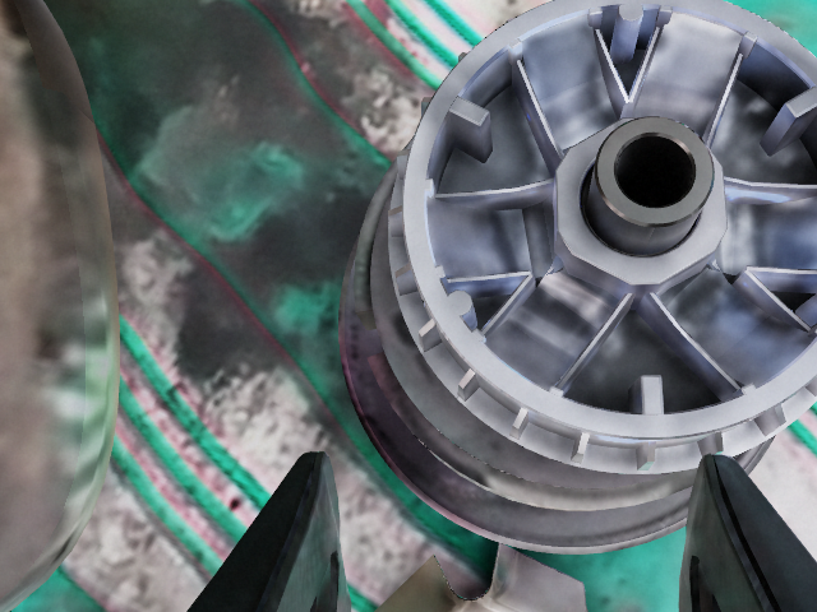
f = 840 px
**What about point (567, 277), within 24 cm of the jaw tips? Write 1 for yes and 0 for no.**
1

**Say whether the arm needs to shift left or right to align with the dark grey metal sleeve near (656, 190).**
To grasp the dark grey metal sleeve near (656, 190), the jaws have to slide right.

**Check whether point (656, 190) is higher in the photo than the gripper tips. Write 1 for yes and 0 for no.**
1.

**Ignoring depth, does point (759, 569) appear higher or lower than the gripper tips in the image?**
Point (759, 569) is lower in the image.

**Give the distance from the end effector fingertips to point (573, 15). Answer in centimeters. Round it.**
Measured from the fingertips, point (573, 15) is 13 cm away.

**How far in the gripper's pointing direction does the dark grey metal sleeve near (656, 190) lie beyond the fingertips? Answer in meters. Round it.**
To be level with the dark grey metal sleeve near (656, 190), the gripper must still advance 0.10 m.

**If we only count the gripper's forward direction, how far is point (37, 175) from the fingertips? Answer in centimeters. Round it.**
Measured along the approach axis, the fingertips are short of point (37, 175) by 16 cm.

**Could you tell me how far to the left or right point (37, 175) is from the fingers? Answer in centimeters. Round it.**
Taken left-right from the claw, point (37, 175) is located 15 cm left.

